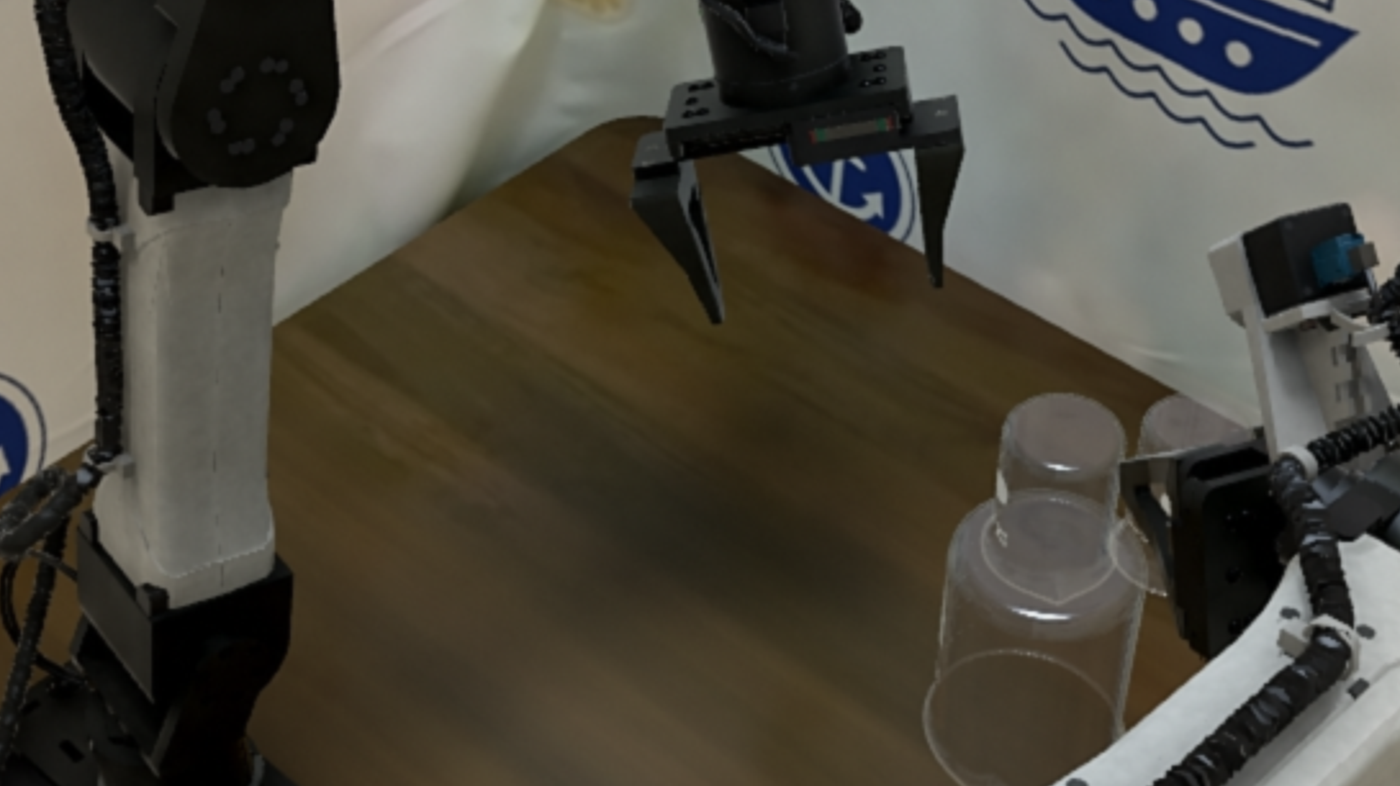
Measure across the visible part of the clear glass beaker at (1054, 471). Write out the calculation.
Actual span ~ 8.9 cm
Endpoints: (1043, 601), (1062, 393)
Apparent span = sqrt((1062 - 1043)**2 + (601 - 393)**2) = 209 px
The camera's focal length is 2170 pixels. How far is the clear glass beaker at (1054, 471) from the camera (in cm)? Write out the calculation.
Depth = focal length * actual span / apparent span = 2170 * 8.9 / 209 = 92.4 cm
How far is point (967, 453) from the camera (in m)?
1.163
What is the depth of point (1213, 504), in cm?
70.7
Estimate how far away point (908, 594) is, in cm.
108.9
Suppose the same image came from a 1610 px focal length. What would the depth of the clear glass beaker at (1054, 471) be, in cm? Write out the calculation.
Depth = focal length * actual span / apparent span = 1610 * 8.9 / 209 = 68.6 cm
